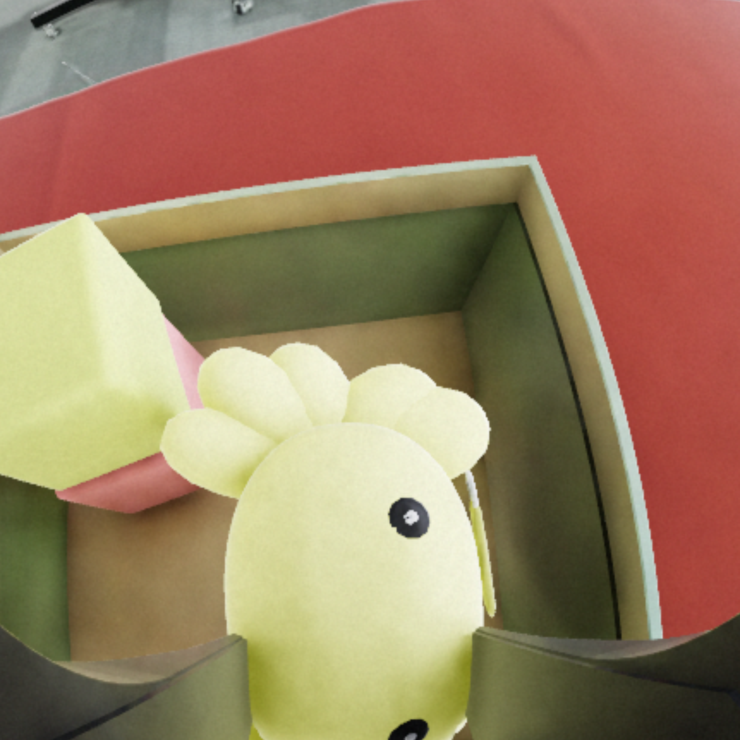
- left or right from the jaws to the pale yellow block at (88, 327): left
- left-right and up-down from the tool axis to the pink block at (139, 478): left: 7 cm / up: 0 cm
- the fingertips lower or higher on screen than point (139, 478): lower
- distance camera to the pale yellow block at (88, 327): 12 cm
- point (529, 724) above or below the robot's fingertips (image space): below
